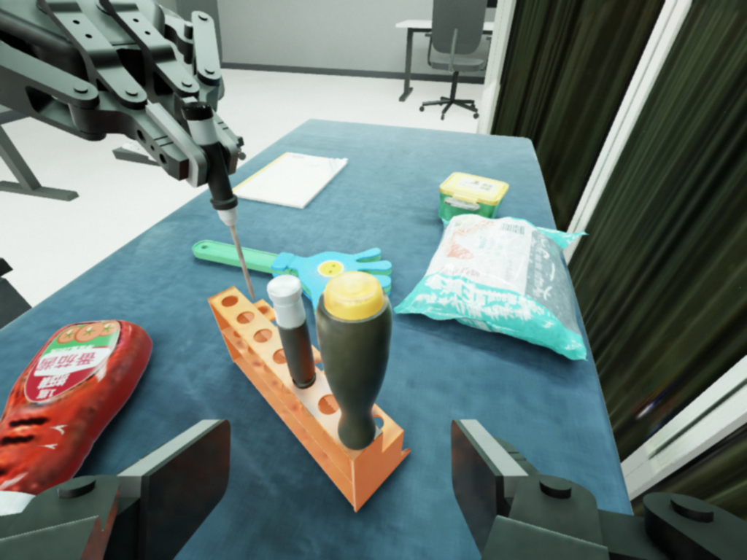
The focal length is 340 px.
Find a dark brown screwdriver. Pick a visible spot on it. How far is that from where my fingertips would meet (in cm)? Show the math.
Where the fingertips would meet: pixel (340, 452), depth ≈ 10.2 cm
Dark brown screwdriver: pixel (361, 305), depth ≈ 12.2 cm
Forward = object depth - fingertip depth = 12.2 - 10.2 = 2.0 cm
Right of the fingertips ≈ 0.6 cm
Down from the fingertips ≈ -4.3 cm
Total distance = √(forward² + right² + down²) = √(2.0² + 0.6² + (-4.3)²) = 4.8 cm
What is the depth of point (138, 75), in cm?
18.6
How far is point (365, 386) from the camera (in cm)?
14.3
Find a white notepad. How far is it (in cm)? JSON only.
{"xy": [273, 181], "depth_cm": 62.9}
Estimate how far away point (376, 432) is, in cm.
19.3
